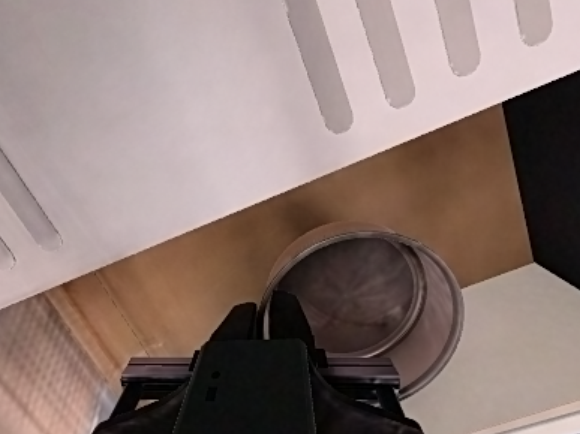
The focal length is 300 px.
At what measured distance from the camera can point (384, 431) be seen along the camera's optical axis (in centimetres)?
9.8

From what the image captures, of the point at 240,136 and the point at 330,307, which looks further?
the point at 330,307

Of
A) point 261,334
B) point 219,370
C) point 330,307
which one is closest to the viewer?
point 219,370

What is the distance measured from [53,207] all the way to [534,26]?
0.151 m

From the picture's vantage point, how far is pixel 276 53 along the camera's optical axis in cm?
8.2

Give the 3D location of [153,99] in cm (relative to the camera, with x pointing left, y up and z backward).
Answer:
(4.0, 3.5, -8.5)

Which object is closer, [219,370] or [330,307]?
[219,370]

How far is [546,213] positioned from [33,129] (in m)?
0.258

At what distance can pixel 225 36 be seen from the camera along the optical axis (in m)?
0.080

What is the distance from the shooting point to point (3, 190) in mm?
92

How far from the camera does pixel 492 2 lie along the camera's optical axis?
8.0 centimetres

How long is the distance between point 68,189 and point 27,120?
2.3 centimetres

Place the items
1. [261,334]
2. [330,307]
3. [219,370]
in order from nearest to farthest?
[219,370], [261,334], [330,307]

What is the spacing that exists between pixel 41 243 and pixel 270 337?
0.088 meters

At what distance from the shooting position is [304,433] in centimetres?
6.4

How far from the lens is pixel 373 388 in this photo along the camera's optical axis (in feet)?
0.400

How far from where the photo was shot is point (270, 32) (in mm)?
80

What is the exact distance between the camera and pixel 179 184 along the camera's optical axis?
0.094m

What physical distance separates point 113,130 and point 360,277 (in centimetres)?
13.7

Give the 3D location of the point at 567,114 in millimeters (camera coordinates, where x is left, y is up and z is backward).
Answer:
(-133, 51, -150)

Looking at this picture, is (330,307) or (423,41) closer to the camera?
(423,41)

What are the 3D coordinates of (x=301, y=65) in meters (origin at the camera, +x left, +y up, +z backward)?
(-0.003, 0.044, -0.083)

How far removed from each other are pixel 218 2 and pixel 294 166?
50 mm
